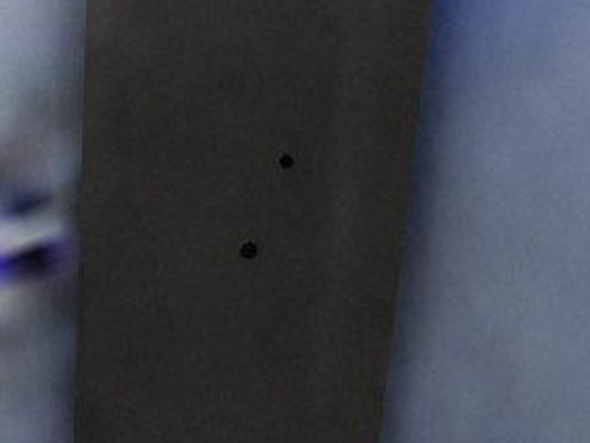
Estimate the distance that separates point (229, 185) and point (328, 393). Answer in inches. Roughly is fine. Approximately 1 inch.
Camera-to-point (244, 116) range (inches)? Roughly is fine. Approximately 3 inches.
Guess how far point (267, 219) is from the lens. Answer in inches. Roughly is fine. Approximately 3 inches.
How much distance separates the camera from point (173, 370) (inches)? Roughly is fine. Approximately 3 inches.
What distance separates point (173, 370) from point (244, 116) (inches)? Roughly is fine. Approximately 1 inch.
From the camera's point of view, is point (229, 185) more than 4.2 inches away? No.
